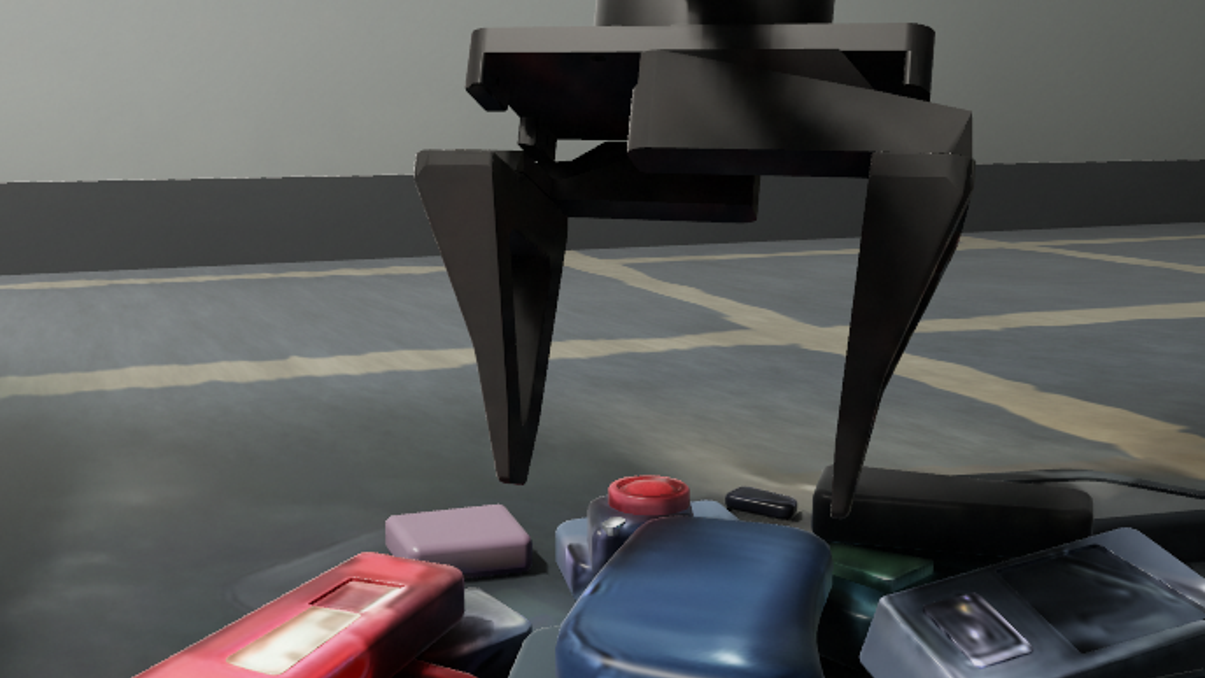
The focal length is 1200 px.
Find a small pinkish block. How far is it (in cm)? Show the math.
Pixel: (459, 547)
Edge pixels: (389, 551), (529, 536)
Size in the image = √((529 − 389)² + (551 − 536)²) = 141 px
Physical size ≈ 4.9 cm
Distance from the camera = focal length × physical size ÷ size in the image = 1200 × 4.9 ÷ 141 = 41.7 cm
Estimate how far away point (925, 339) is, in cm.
84.8
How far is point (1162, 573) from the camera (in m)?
0.320
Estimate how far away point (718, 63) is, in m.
0.255
